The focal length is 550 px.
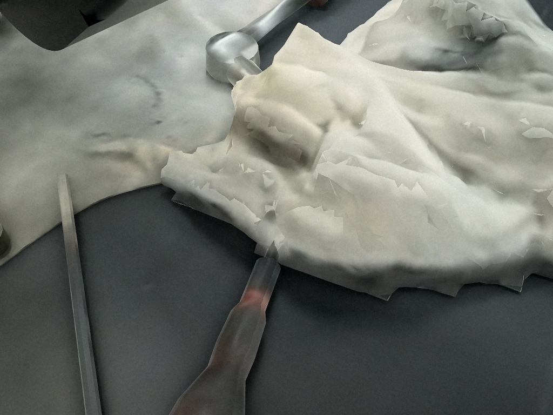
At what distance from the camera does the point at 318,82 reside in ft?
0.62

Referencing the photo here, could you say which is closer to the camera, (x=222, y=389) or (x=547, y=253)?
(x=222, y=389)

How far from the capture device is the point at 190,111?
0.791ft

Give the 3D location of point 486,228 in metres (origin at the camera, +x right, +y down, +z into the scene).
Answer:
(0.067, 0.007, 0.176)

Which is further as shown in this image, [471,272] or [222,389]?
[471,272]

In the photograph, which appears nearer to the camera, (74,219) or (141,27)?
(74,219)

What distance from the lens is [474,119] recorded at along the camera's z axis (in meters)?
0.19

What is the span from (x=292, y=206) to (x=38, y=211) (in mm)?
100

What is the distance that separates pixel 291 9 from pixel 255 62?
0.05 m

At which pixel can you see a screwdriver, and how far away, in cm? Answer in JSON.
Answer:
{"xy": [219, 380], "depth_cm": 14.8}

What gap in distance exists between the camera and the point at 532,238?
0.18 metres

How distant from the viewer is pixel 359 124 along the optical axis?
0.18 m

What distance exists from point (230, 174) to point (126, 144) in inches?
2.26

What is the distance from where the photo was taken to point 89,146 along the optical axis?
0.23 metres

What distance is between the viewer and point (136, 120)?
238 millimetres

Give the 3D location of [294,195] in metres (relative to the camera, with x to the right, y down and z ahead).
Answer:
(0.006, -0.004, 0.175)

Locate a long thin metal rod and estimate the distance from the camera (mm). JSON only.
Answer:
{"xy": [73, 260], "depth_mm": 188}

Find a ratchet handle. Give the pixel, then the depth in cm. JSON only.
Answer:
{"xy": [220, 62], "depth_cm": 24.4}

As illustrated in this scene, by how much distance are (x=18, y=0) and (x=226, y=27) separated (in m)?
0.20

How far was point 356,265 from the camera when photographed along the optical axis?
0.17m
